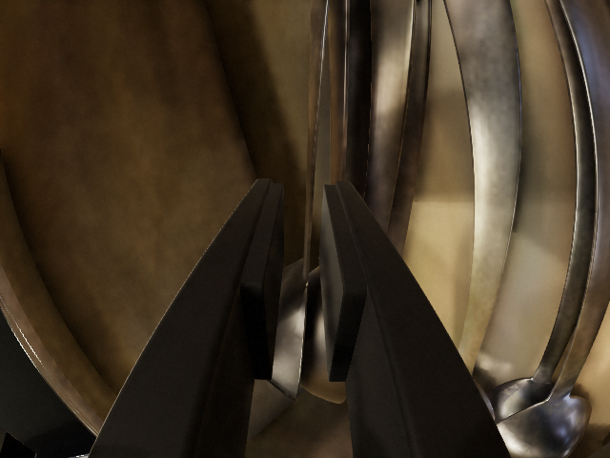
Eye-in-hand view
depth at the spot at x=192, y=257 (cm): 12.4
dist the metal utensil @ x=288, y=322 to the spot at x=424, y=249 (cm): 5.8
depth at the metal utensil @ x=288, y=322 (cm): 10.1
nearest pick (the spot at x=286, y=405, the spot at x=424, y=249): spot at x=424, y=249
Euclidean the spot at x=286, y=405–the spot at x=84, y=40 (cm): 24.1
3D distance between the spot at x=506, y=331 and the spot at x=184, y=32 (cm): 20.5
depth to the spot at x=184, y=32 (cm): 11.3
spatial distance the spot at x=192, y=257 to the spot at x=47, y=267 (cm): 6.9
